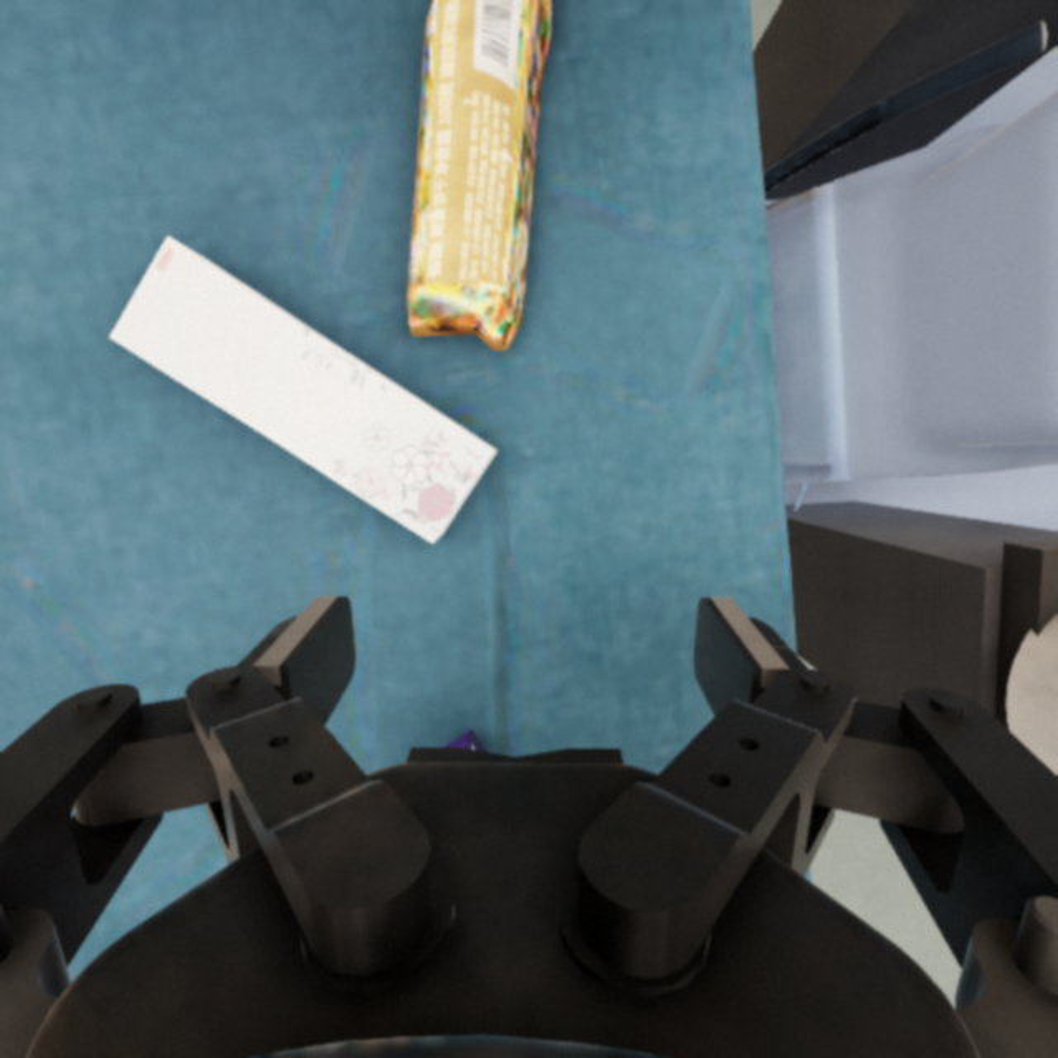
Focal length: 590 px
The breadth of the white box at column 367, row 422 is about 6 cm.
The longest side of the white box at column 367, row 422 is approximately 19 cm.
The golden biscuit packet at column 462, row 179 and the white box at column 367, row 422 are 13 cm apart.
